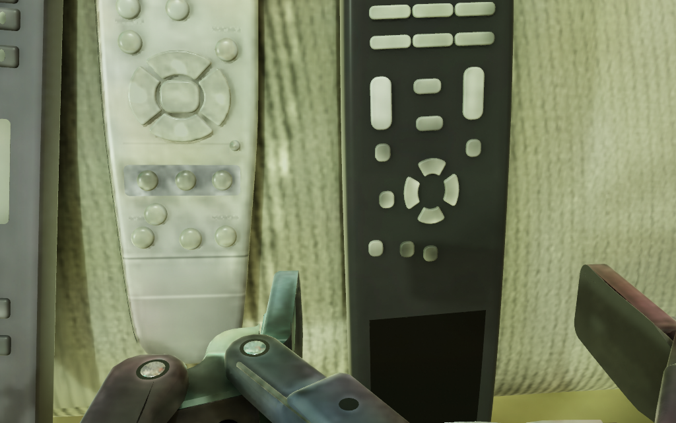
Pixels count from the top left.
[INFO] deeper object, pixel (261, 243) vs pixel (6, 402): pixel (261, 243)
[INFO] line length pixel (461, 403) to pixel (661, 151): 132 mm
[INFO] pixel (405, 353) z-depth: 210 mm
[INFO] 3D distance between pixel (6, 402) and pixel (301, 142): 126 mm
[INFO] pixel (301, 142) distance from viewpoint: 208 mm
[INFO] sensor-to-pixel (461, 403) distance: 223 mm
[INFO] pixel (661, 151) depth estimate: 238 mm
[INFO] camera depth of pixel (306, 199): 214 mm
